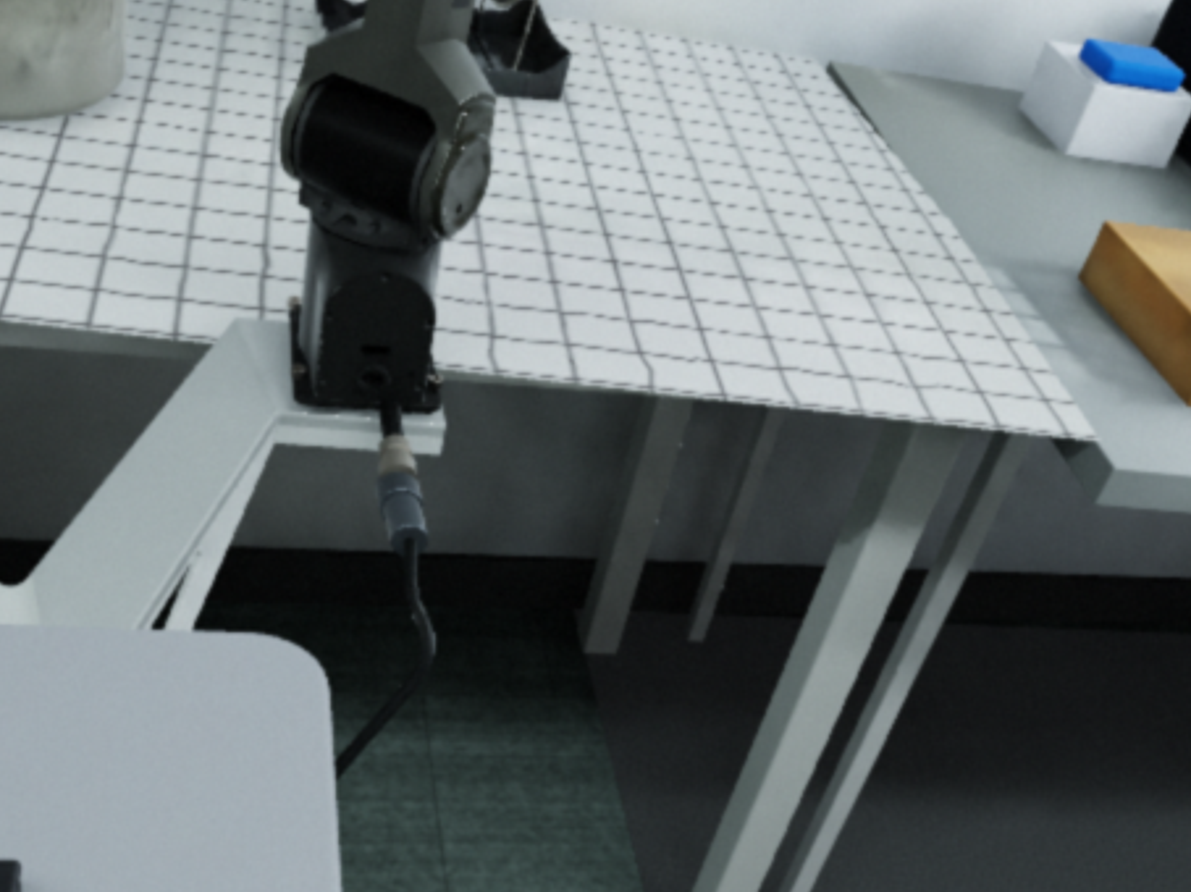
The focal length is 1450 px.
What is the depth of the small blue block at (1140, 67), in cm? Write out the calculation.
Real size ~ 9.4 cm
Opposite edges: (1078, 57), (1182, 74)
Size in pixels = sqrt((1182 - 1078)**2 + (74 - 57)**2) = 105 px
Distance = focal length * real size / size in pixels = 1450 * 9.4 / 105 = 129.8 cm
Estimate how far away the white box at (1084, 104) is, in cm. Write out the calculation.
Real size ~ 15.3 cm
Opposite edges: (1029, 81), (1177, 144)
Size in pixels = sqrt((1177 - 1029)**2 + (144 - 81)**2) = 161 px
Distance = focal length * real size / size in pixels = 1450 * 15.3 / 161 = 137.8 cm
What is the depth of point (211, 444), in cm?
77.0
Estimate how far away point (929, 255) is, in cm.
112.5
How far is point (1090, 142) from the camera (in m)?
1.358
